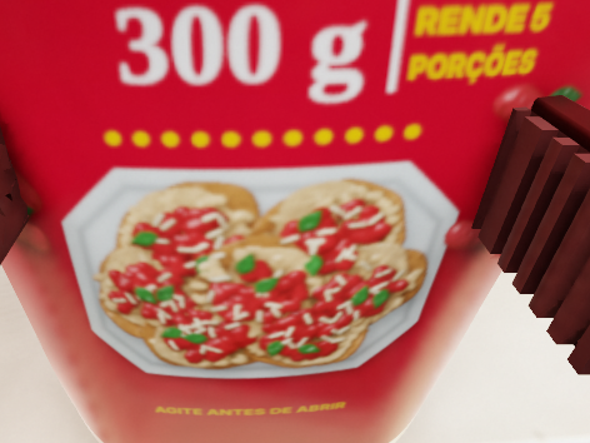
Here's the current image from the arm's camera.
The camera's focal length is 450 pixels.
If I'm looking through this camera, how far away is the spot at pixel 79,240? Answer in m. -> 0.068 metres
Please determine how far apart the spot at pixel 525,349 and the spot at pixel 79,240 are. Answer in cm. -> 17.7 centimetres
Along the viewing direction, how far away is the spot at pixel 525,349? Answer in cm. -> 18.9 centimetres
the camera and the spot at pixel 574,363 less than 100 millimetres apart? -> yep
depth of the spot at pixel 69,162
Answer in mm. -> 60 millimetres
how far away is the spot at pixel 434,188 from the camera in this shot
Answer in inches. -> 2.7 inches
